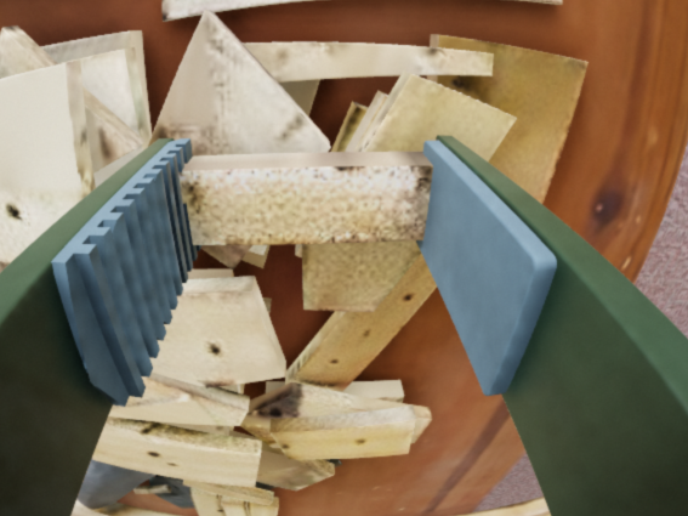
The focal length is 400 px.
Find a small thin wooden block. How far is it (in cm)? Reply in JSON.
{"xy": [285, 202], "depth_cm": 7.5}
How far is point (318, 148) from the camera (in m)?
0.084
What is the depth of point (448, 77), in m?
0.094
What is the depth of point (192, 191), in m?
0.074
